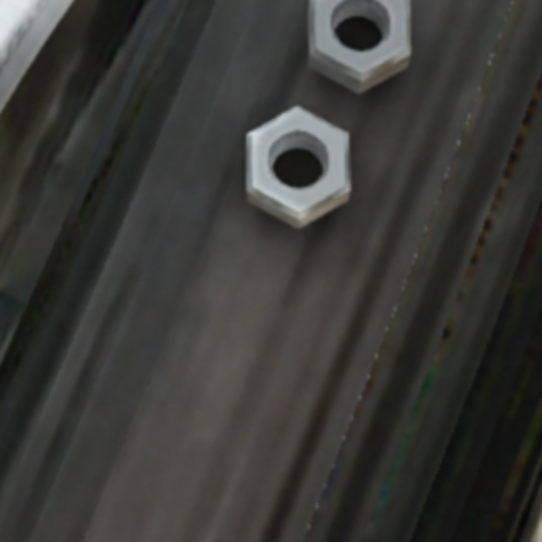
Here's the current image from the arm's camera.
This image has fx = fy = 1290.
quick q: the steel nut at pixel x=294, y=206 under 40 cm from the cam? yes
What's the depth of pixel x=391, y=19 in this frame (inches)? The depth is 8.9 in.
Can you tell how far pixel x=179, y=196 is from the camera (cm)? Roughly 23.2 cm from the viewpoint.
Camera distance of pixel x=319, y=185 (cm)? The camera is 21.8 cm from pixel x=319, y=185.
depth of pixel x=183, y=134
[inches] Depth: 9.5 in.
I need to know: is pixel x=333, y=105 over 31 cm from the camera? no
